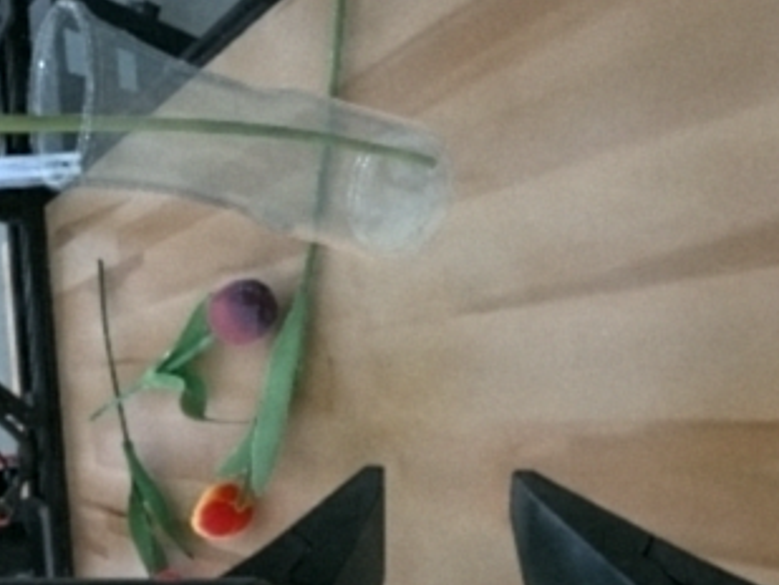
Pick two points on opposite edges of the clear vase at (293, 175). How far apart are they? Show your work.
Real span ≈ 14.2 cm
Opposite edges: (30, 81), (442, 229)
Span in the image = √((442 - 30)² + (229 - 81)²) = 438 px
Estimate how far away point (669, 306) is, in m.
0.17
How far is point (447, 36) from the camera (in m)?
0.22
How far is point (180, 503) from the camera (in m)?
0.40
